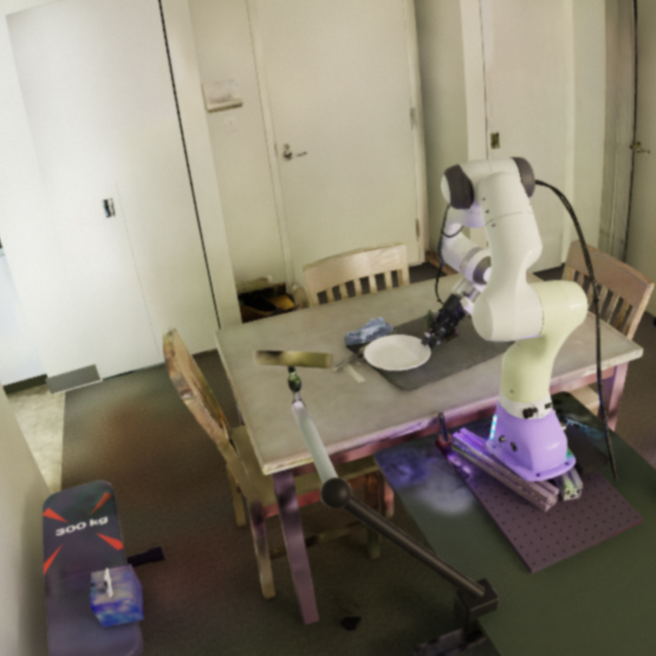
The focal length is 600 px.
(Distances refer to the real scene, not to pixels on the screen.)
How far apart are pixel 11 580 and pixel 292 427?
1.003 m

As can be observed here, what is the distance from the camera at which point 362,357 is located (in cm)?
181.3

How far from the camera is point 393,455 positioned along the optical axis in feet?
4.794

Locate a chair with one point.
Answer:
[233,442]

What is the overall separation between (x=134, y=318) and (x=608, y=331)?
243.2cm

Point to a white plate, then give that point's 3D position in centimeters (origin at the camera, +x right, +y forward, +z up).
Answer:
[394, 351], at (19.9, 181.1, -7.0)

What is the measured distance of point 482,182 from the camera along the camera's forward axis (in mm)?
1231

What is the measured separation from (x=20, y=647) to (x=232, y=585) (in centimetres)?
79.9

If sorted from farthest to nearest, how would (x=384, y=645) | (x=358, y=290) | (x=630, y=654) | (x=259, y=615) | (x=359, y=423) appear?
(x=358, y=290) > (x=259, y=615) > (x=384, y=645) > (x=359, y=423) > (x=630, y=654)

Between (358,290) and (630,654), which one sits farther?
(358,290)

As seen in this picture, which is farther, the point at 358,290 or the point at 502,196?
the point at 358,290

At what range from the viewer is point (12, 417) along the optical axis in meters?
2.086

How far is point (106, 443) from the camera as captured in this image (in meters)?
2.794

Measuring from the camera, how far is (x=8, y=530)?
66.05 inches

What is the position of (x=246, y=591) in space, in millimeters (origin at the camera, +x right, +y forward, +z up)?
(-284, 1968, -924)

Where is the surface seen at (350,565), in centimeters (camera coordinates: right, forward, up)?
(8.4, 203.7, -84.5)

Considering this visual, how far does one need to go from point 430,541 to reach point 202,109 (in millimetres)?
2435

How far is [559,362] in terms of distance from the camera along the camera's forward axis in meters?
1.702

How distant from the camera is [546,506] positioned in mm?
1211
